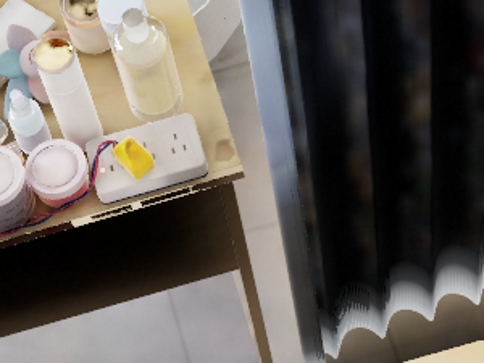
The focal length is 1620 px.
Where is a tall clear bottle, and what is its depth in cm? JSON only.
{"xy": [144, 87], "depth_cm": 179.7}
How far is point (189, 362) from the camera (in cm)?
246.4
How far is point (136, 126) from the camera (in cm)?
187.1
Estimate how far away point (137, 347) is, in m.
2.49
